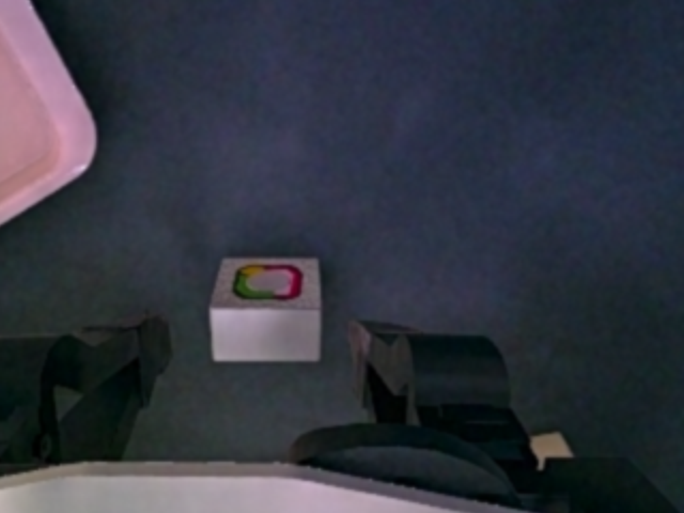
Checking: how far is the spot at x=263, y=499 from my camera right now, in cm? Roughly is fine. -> 8 cm
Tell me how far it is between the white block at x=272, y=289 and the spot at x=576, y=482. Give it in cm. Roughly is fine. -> 12 cm
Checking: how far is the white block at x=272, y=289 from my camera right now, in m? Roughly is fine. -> 0.20 m
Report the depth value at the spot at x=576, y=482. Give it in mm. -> 99 mm
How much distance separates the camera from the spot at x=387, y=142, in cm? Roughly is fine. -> 20 cm
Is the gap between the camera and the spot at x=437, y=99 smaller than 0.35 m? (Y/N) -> Y
